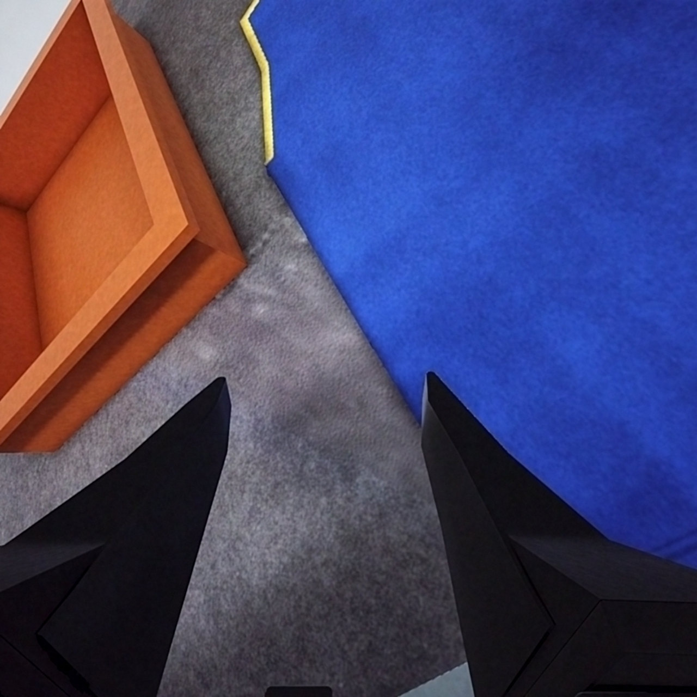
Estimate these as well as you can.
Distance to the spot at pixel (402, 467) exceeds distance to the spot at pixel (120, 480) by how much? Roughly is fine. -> 0.12 m.
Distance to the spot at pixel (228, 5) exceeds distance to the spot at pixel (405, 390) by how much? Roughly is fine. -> 0.16 m.
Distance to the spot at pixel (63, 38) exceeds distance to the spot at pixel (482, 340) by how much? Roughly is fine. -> 0.20 m.
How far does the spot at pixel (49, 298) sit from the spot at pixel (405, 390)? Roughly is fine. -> 0.40 m.
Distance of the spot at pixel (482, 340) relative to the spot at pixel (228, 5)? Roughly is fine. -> 0.37 m.
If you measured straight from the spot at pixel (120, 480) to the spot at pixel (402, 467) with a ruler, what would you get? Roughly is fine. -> 0.14 m.
